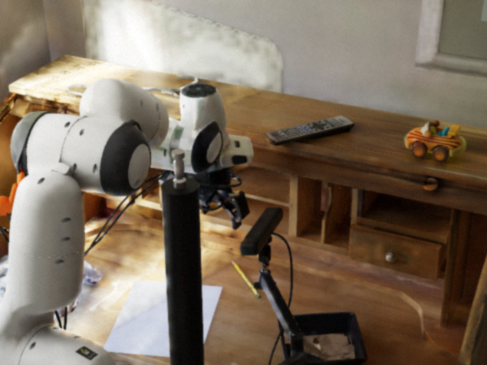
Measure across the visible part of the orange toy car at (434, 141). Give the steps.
Actual size ≈ 10.3 cm
Opposite edges: (411, 153), (459, 130)
Size in the image = sqrt((459 - 411)^2 + (153 - 130)^2) = 53 px
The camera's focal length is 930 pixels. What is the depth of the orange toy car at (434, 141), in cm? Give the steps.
Depth = focal length * actual size / size in the image = 930 * 10.3 / 53 = 180.7 cm
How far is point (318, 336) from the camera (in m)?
2.040
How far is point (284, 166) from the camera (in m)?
1.997
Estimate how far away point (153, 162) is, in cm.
178.1
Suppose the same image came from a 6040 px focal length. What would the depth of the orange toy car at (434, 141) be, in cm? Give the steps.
Depth = focal length * actual size / size in the image = 6040 * 10.3 / 53 = 1173.8 cm
